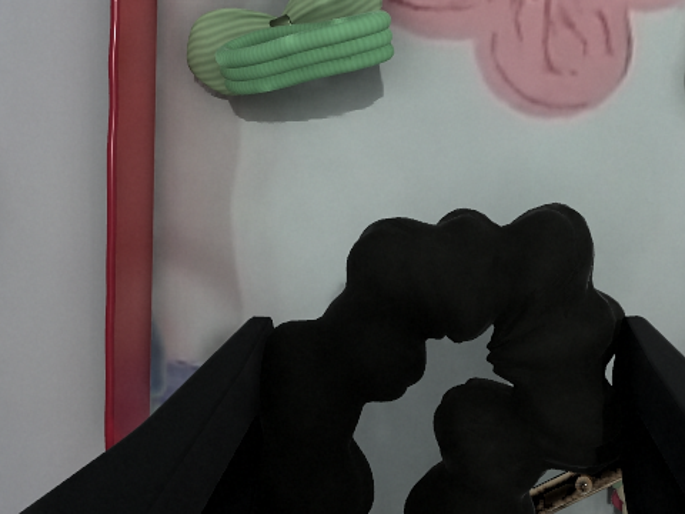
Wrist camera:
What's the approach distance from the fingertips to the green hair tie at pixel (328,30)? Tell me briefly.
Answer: 6.9 centimetres forward.
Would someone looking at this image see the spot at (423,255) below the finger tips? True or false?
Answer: False.
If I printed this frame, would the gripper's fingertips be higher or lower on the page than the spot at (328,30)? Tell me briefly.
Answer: In the frame, the gripper's fingertips appear lower than the spot at (328,30).
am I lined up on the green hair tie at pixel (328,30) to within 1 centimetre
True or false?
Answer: False.
